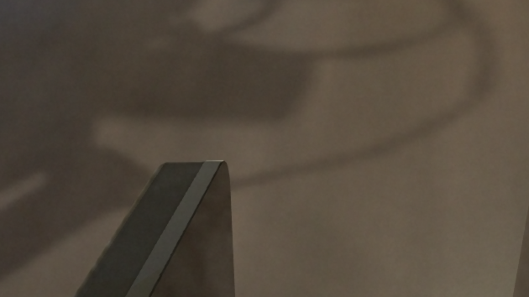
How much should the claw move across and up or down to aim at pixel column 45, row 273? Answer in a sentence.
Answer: The alignment correction needed for pixel column 45, row 273 in the end effector's frame is 116 millimeters to the left and 83 millimeters down.
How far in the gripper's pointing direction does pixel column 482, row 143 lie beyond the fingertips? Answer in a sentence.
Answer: Measured along the approach axis, the fingertips are short of pixel column 482, row 143 by 224 millimeters.
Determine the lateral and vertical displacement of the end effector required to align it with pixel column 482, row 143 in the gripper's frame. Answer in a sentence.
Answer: The alignment correction needed for pixel column 482, row 143 in gripper coordinates is 17 millimeters to the right and 60 millimeters down.
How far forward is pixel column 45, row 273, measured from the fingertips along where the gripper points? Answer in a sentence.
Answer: The along-axis distance from the fingertips to pixel column 45, row 273 works out to 167 millimeters.
